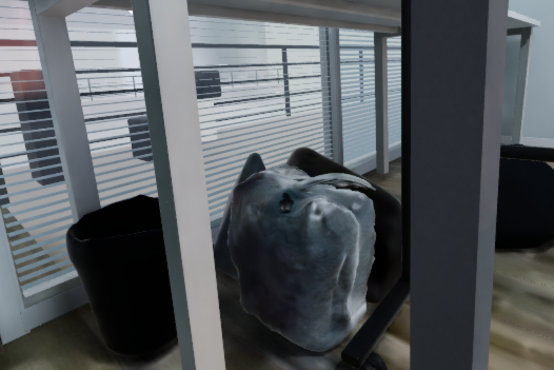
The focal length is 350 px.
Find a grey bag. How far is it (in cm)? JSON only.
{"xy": [302, 240], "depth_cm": 60.7}
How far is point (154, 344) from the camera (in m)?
0.728
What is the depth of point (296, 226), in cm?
61.2
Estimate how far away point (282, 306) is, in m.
0.678
